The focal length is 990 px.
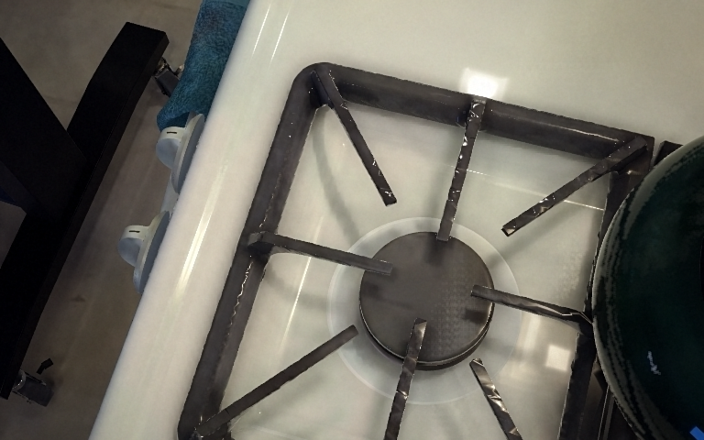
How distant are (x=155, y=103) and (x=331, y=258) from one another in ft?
3.84

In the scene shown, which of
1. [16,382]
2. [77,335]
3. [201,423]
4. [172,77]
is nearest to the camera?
[201,423]

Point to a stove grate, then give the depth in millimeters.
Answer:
(305, 100), 624 millimeters

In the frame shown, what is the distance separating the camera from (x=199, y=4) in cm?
173.7

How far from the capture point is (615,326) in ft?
1.57

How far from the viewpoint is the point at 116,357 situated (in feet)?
4.97

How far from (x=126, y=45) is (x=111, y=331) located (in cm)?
44.9

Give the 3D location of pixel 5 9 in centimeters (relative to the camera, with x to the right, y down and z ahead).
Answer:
(-61.1, -37.1, 175.2)

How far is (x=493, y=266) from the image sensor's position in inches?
24.35

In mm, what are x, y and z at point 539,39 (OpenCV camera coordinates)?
(122, -117, 647)

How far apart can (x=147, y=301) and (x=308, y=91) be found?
164mm

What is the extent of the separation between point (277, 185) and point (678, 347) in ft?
0.85

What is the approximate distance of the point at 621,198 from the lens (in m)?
0.60

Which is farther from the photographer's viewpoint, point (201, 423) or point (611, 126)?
point (611, 126)

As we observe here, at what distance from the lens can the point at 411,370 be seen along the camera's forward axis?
542mm

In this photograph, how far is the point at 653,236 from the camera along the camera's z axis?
1.562 ft

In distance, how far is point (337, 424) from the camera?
1.931 feet

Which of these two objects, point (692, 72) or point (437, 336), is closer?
point (437, 336)
